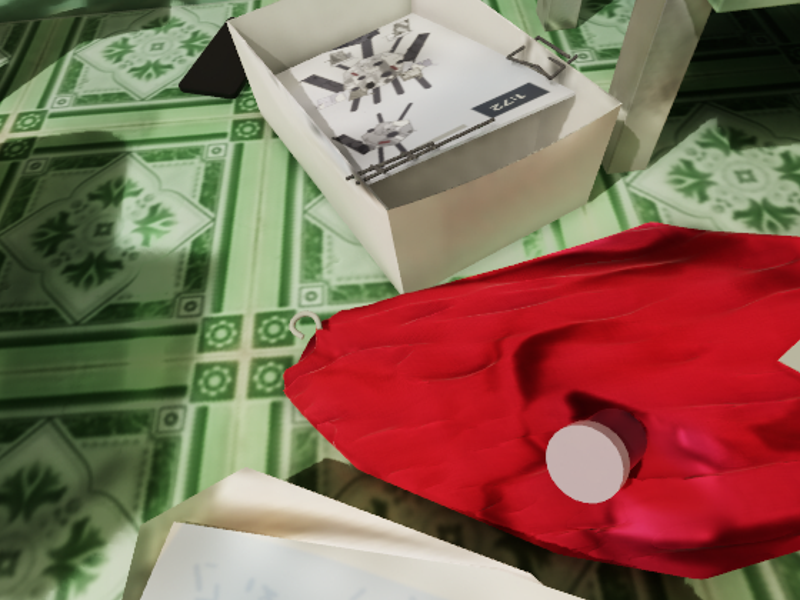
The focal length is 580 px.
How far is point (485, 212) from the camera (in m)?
0.467
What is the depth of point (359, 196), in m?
0.465
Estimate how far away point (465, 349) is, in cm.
42.6
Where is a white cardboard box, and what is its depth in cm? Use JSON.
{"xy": [515, 207], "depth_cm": 48.6}
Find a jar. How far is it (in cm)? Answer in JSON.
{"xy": [587, 445], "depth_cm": 34.2}
